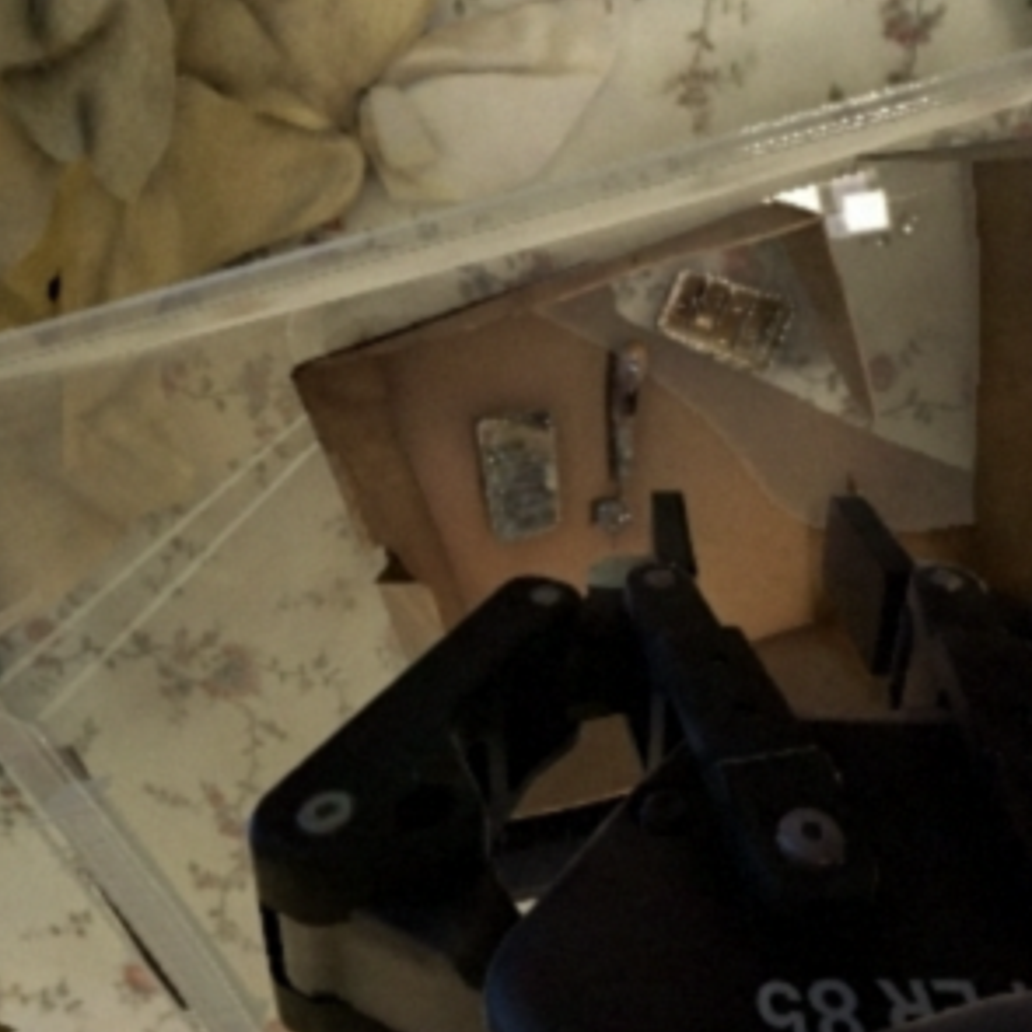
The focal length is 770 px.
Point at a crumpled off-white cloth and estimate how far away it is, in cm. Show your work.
Location: (456, 120)
Opposite edges: (364, 145), (611, 63)
Size in the image = sqrt((611 - 364)^2 + (145 - 63)^2) = 260 px
Real size ≈ 13.7 cm
Distance = focal length * real size / size in the image = 770 * 13.7 / 260 = 40.6 cm
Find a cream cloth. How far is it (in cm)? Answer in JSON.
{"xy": [82, 110], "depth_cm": 28.2}
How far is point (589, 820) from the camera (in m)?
0.451
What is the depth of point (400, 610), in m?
0.392
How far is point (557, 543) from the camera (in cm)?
49.1
